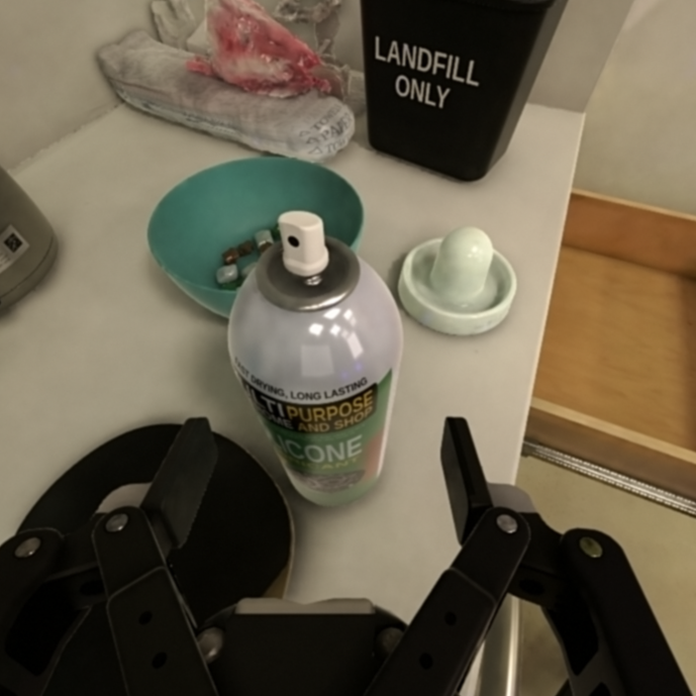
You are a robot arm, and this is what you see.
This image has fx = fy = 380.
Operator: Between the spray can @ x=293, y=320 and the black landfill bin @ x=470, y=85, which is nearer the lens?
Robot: The spray can
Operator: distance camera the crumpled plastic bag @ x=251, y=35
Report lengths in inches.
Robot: About 17.0 inches
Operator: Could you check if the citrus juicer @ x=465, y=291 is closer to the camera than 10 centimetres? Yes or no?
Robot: No
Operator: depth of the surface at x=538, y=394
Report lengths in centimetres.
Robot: About 46.8 centimetres
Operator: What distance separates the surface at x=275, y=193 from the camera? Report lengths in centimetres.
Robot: About 37.9 centimetres
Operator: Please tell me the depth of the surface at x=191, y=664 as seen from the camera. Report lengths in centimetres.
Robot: About 6.9 centimetres
